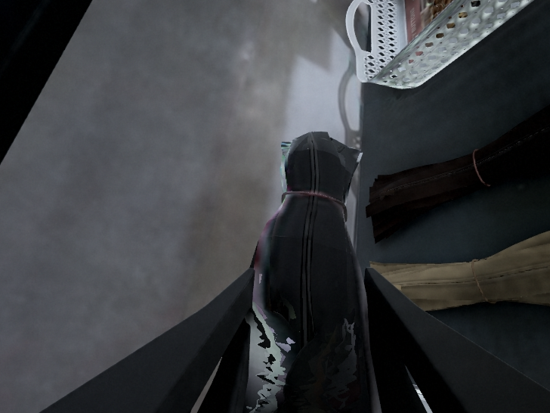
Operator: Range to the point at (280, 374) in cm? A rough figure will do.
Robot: 10 cm.
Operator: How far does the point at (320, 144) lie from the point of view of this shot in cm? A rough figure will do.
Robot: 17 cm.
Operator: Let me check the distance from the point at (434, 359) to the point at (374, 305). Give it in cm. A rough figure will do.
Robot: 4 cm.
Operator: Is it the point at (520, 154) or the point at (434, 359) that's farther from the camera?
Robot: The point at (520, 154).
